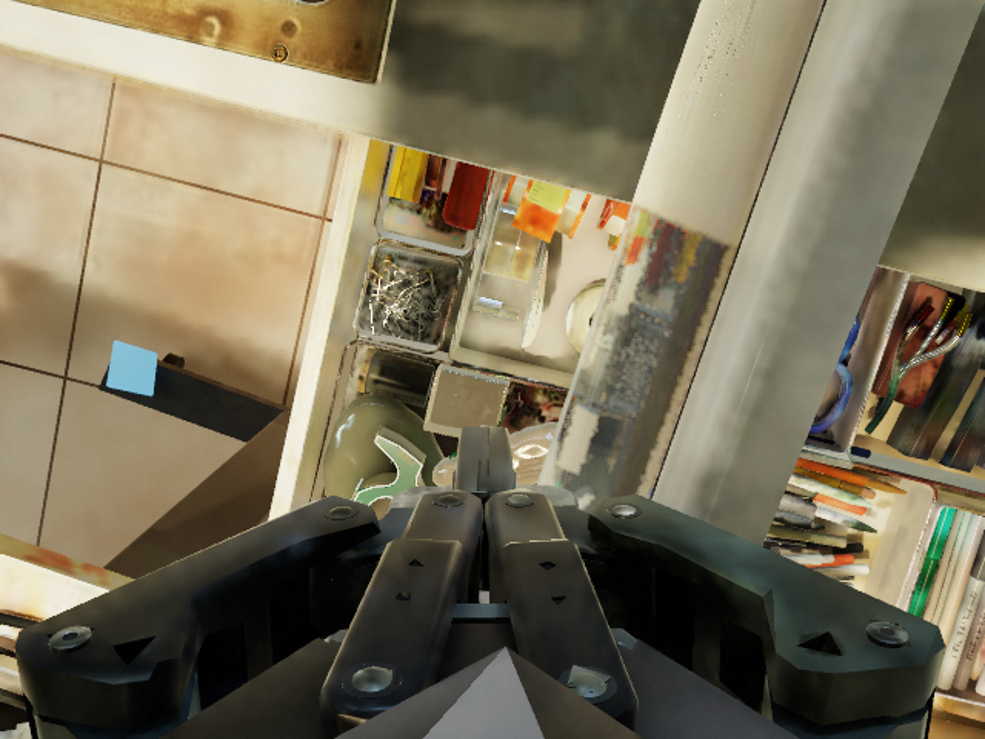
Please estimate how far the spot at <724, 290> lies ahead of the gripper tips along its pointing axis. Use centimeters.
3.2 centimeters in the pointing direction.
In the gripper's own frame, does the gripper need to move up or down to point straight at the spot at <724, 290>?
In the gripper's frame, pointing straight at the spot at <724, 290> requires the gripper to move up.
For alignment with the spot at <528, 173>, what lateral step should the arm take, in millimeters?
21 millimeters right to line up with the spot at <528, 173>.
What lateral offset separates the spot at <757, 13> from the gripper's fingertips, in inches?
Roughly 3.1 inches right for the spot at <757, 13>.
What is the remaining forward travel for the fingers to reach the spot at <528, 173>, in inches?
12.1 inches forward.
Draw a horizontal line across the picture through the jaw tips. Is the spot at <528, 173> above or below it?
The spot at <528, 173> appears above the jaw tips in the picture.
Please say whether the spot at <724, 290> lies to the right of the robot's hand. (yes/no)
Yes.
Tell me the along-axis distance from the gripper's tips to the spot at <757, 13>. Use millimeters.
Around 93 millimeters forward.
